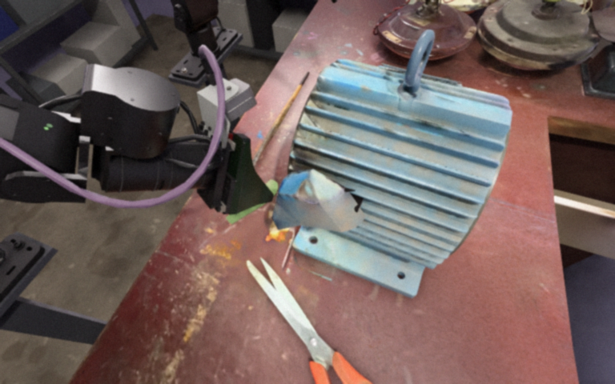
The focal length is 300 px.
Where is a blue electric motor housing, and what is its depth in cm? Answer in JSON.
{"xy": [415, 145], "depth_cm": 27.4}
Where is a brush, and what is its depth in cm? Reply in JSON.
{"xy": [261, 149], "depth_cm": 53.9}
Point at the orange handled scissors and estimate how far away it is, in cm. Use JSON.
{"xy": [319, 348], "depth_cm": 36.7}
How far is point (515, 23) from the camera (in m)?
0.590
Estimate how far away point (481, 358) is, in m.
0.363
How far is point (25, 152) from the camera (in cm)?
23.9
